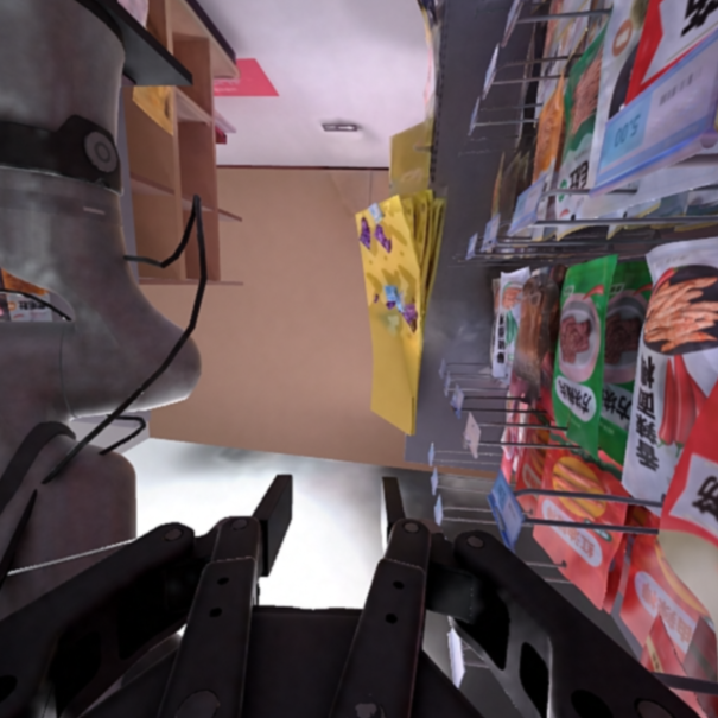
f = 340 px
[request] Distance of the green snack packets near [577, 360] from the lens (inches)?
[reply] 18.1 in
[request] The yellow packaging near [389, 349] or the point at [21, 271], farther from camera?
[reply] The yellow packaging near [389, 349]
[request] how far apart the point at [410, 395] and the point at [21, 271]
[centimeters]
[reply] 93.7 cm
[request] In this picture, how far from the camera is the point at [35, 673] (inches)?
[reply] 2.4 in
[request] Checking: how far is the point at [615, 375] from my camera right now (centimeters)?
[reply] 45.1 cm
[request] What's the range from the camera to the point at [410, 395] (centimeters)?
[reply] 109.7 cm
